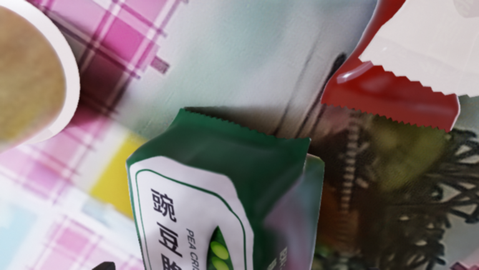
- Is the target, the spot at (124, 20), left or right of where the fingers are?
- left
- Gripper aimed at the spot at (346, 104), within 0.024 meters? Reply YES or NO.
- NO
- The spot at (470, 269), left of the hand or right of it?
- right
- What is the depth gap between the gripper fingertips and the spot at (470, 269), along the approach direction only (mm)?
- 25 millimeters
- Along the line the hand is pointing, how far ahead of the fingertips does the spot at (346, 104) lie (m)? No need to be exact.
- 0.01 meters
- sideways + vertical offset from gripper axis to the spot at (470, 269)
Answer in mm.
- right by 80 millimeters, down by 16 millimeters
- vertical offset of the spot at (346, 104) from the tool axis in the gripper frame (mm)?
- up by 48 millimeters
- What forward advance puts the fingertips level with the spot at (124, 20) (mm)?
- 25 millimeters
